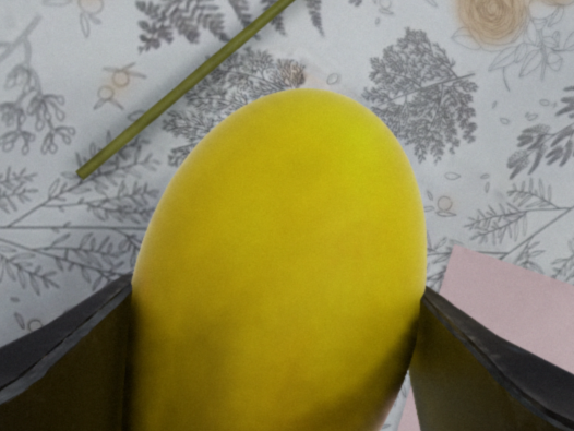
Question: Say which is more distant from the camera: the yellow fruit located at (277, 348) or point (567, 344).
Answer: The farther one is point (567, 344).

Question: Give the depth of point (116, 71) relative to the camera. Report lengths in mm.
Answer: I'd estimate 255 millimetres.

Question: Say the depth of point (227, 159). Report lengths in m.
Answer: 0.124 metres from the camera.

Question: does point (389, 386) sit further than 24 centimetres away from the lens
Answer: nope

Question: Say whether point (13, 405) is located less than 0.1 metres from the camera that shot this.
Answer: yep

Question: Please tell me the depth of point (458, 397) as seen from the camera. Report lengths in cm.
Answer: About 10.6 centimetres.

